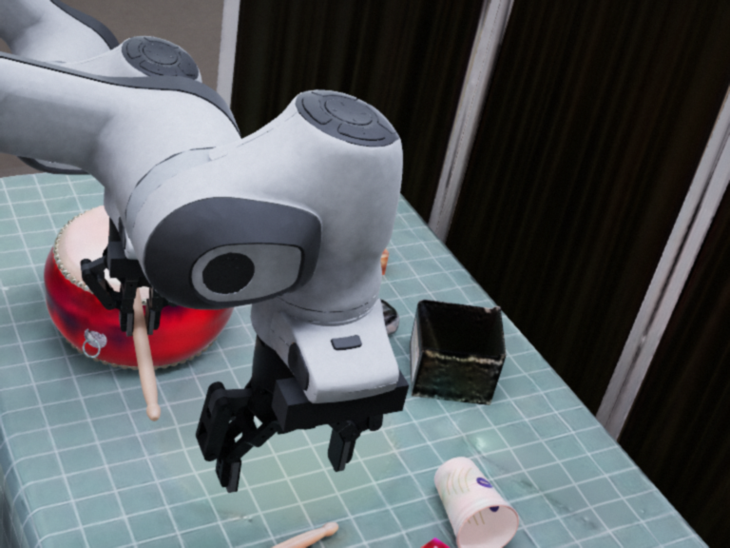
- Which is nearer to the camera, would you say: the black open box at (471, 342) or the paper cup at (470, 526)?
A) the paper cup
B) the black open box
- A
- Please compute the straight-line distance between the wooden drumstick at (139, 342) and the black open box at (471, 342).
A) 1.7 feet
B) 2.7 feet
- A
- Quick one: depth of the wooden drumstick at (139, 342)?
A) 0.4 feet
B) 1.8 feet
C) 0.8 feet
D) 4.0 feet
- D
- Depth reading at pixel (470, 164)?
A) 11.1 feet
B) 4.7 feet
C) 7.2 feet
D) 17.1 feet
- C
